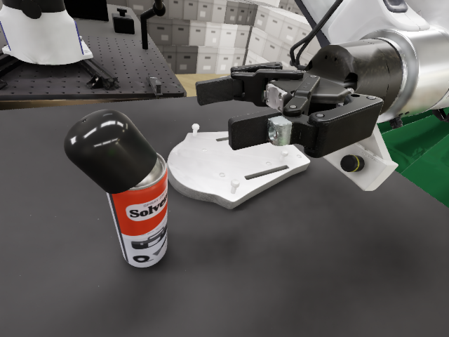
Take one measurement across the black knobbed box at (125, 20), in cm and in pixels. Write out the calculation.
Physical span: about 8.4 cm
Edges: (112, 21), (133, 20)
Span in pixels = sqrt((133 - 112)^2 + (21 - 20)^2) = 21 px
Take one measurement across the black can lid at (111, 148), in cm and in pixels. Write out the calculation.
Physical span: about 4.9 cm
Edges: (86, 174), (135, 125)
Span in pixels = sqrt((135 - 86)^2 + (174 - 125)^2) = 69 px
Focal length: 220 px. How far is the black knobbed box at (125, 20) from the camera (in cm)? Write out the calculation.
Distance from the camera = focal length * physical span / span in pixels = 220 * 8.4 / 21 = 88.0 cm
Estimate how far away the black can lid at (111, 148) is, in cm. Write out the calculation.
Distance from the camera = focal length * physical span / span in pixels = 220 * 4.9 / 69 = 15.6 cm
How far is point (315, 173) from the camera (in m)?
0.459
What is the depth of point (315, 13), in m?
0.313
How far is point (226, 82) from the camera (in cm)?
22.0
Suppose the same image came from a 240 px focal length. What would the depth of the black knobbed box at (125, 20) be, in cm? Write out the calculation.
Distance from the camera = focal length * physical span / span in pixels = 240 * 8.4 / 21 = 96.0 cm
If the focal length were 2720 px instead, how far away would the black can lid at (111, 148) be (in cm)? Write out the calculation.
Distance from the camera = focal length * physical span / span in pixels = 2720 * 4.9 / 69 = 193.2 cm
